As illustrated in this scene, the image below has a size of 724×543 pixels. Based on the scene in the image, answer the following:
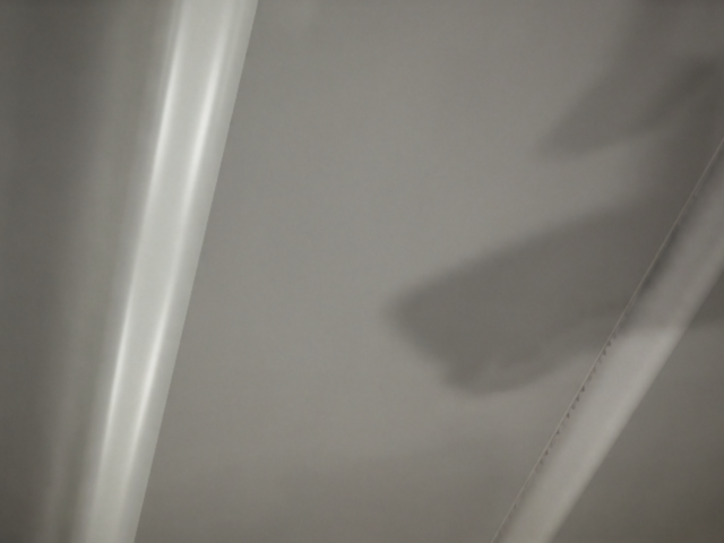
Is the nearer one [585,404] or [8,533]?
[8,533]

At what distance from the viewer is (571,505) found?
26.9 cm

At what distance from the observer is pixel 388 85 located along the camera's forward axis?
117 millimetres

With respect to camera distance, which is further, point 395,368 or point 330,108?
point 395,368

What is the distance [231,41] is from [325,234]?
0.168ft

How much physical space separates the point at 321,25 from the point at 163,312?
0.259ft

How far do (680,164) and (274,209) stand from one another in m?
0.150

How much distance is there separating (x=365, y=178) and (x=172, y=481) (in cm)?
10.8

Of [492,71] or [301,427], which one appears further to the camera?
[301,427]

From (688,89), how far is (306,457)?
0.177 metres

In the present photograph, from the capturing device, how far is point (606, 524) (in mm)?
300

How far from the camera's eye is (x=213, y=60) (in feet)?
0.332

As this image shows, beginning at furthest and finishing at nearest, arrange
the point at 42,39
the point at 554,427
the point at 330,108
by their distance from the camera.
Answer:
the point at 554,427 → the point at 330,108 → the point at 42,39

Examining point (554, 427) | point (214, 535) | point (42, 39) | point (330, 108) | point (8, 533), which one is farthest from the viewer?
point (554, 427)

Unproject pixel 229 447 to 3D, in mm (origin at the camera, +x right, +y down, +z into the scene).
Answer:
(-41, 55, 147)

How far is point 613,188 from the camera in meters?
0.167

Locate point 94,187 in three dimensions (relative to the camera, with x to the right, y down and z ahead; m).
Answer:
(-0.061, -0.019, 0.107)

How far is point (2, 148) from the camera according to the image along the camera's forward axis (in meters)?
0.094

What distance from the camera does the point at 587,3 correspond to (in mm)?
131

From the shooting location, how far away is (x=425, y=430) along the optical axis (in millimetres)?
183

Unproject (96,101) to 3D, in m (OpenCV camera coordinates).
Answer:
(-0.057, -0.036, 0.100)

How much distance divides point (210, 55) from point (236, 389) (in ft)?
0.292

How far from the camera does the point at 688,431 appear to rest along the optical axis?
0.945ft
